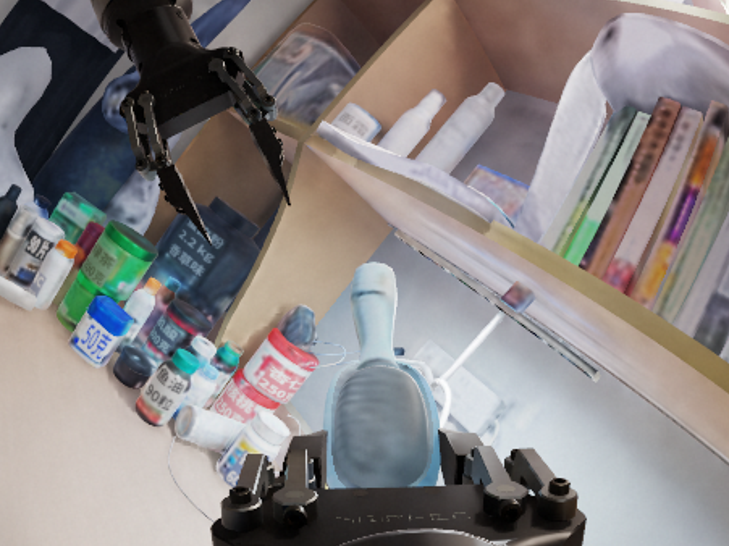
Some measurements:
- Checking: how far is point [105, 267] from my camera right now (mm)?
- Roughly 692 mm.
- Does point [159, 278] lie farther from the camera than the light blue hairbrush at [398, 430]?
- Yes.
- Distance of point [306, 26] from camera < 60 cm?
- No.
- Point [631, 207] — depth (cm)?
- It's 44.2 cm away.
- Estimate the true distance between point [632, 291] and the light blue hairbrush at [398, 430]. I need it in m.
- Estimated: 0.309 m.
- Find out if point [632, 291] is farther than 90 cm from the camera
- No.
